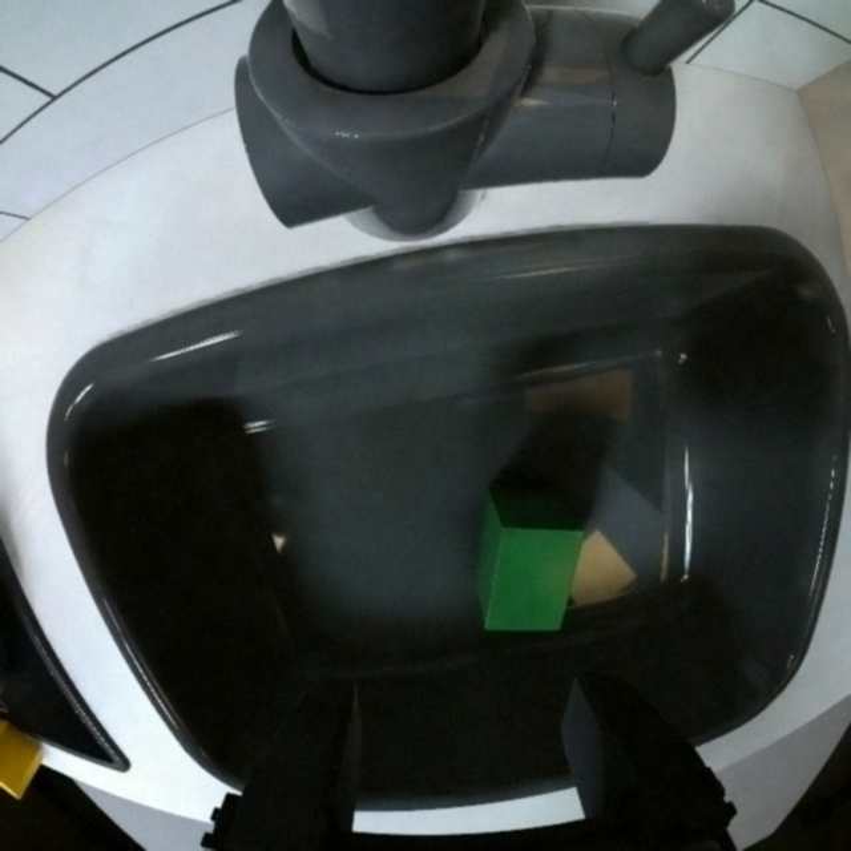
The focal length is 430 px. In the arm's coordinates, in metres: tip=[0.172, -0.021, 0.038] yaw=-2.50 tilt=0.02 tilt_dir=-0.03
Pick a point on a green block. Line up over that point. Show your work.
Green block: at (537, 581)
Where the gripper would land: (453, 563)
Gap right in the image ≈ 0.024 m
Gap up in the image ≈ 0.014 m (measured in the arm's xy plane; from this camera angle, the point appears below the landing spot)
Image right, in the arm's axes = (cos(yaw), sin(yaw)) = (cos(-2.50), sin(-2.50)) = (-0.801, -0.598)
Image up, in the arm's axes = (-sin(yaw), cos(yaw)) = (0.598, -0.801)
Move = gap right · image right + gap up · image up = 0.024 · (-0.801, -0.598) + 0.014 · (0.598, -0.801) = (-0.011, -0.026) m
Goal = tip + move = (0.172, -0.021) + (-0.011, -0.026) = (0.161, -0.047) m
Distance to move = √((-0.011)² + (-0.026)²) = 0.028 m
Lined up already (within 0.02 m)? 0.028 ≥ 0.02, so no
